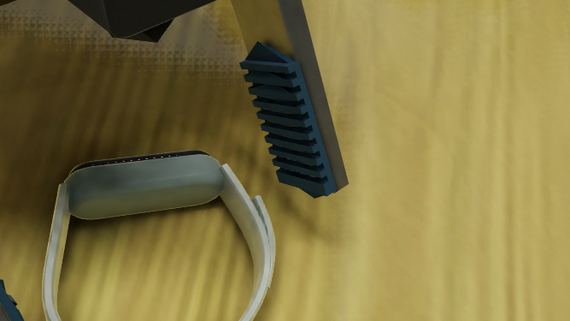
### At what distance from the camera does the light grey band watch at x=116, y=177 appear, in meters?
0.210

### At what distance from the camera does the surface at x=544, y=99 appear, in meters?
0.291

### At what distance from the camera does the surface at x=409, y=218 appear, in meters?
0.247

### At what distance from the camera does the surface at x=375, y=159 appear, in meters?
0.257

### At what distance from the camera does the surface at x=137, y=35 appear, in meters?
0.137

